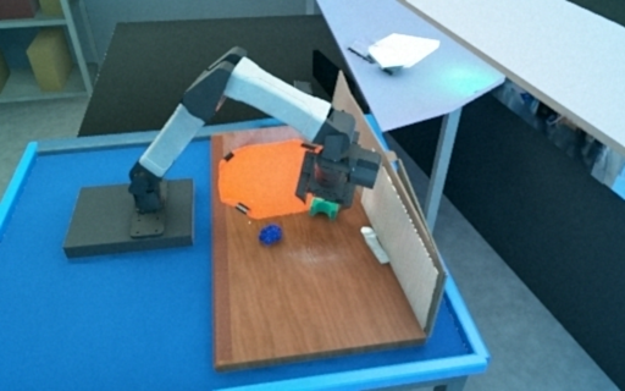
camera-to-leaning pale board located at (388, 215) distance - 105.6cm
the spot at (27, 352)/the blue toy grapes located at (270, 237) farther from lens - the blue toy grapes located at (270, 237)
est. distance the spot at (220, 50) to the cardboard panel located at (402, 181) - 118.5cm
